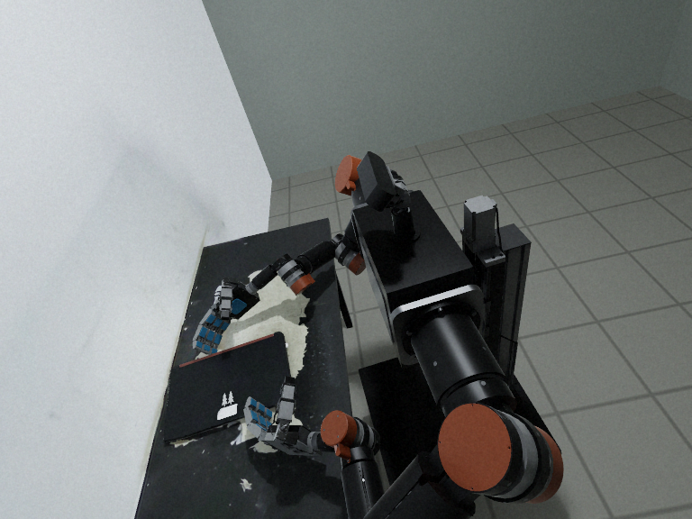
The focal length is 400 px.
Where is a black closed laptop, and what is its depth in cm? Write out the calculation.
Position in the image: (211, 385)
Edge pixels: (166, 406), (289, 365)
Size in the image = sqrt((289 - 166)**2 + (406 - 365)**2) = 130 px
Physical size ~ 39.9 cm
Distance from the camera = focal length * physical size / size in the image = 400 * 39.9 / 130 = 122.8 cm
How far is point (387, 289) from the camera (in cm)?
78.3
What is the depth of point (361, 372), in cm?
163.0
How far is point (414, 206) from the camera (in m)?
0.960
